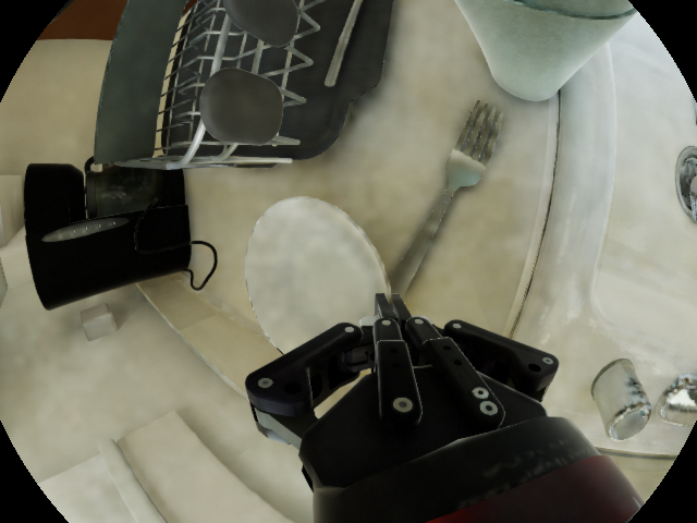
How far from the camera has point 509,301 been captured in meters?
0.18

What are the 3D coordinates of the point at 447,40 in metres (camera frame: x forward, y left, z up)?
(0.149, -0.079, 0.177)

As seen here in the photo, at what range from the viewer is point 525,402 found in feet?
0.22

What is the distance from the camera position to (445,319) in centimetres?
20.9

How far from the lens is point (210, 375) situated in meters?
0.28

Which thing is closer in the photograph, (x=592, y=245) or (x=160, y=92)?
(x=592, y=245)

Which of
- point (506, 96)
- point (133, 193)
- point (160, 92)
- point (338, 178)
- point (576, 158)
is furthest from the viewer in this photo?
point (133, 193)

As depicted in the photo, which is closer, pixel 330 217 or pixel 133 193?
pixel 330 217

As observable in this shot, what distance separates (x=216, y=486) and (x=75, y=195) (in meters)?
0.42

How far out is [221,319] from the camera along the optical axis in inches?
14.92

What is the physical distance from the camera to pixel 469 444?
34mm

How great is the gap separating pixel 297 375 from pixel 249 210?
10.51 inches

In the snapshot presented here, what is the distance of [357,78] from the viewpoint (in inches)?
6.97

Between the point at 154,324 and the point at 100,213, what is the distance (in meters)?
0.21

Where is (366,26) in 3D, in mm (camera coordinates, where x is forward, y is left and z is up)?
(160, -15, 198)

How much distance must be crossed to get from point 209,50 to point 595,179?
469 mm

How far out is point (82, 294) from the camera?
265mm
